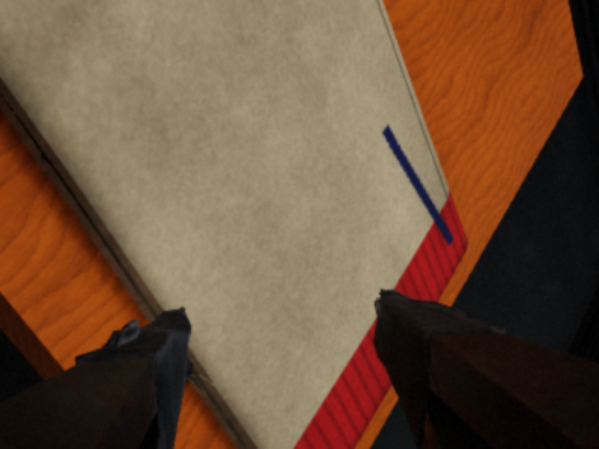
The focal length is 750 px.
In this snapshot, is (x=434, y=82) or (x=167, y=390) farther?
(x=434, y=82)

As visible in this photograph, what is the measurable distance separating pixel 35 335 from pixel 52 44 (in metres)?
0.073

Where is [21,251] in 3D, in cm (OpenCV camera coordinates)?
(-6.9, 0.7, 18.4)

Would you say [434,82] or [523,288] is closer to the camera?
[434,82]

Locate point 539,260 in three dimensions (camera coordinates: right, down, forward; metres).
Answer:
(0.212, 0.032, 0.683)

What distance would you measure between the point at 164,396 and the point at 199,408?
11.6 cm

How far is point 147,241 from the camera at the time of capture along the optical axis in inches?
8.03

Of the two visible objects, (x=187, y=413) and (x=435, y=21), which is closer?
(x=187, y=413)

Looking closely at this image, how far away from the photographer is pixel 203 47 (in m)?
0.215

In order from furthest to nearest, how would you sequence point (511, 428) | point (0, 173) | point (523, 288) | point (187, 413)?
point (523, 288) > point (187, 413) > point (0, 173) > point (511, 428)

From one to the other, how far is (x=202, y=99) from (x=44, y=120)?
5.2 centimetres

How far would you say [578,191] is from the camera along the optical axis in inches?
29.37

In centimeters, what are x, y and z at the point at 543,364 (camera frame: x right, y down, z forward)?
(3.3, 1.9, 10.5)

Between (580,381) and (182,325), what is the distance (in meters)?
0.071

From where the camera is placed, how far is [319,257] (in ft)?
0.865

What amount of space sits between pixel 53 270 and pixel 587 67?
66.8cm

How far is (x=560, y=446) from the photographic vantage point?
0.083 m

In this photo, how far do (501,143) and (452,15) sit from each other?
0.257 ft

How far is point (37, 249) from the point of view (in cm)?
18.7

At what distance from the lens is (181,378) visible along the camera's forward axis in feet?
0.453

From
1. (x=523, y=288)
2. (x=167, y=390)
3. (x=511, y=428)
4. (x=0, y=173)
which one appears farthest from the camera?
(x=523, y=288)

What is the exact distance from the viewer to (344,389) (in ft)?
0.924

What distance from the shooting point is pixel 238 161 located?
0.229 m
